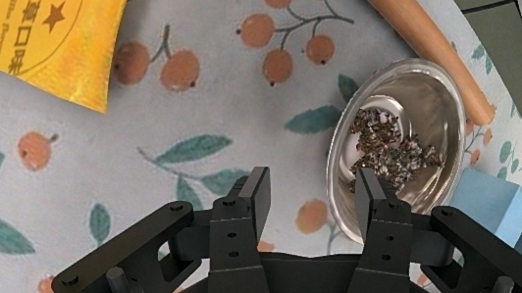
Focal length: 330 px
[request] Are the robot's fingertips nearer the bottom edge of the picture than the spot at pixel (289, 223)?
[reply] No.
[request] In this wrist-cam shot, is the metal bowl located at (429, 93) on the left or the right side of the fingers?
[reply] Right.
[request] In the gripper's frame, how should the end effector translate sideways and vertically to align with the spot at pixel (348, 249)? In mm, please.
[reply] Right 32 millimeters, down 100 millimeters.
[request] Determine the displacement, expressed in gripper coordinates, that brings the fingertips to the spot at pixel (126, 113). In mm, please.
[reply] Left 105 millimeters, up 34 millimeters, forward 19 millimeters.
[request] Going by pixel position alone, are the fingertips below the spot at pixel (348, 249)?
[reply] No.
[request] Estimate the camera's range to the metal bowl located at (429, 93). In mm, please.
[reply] 225 millimeters.
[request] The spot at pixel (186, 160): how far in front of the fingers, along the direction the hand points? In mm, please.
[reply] 35 millimeters.
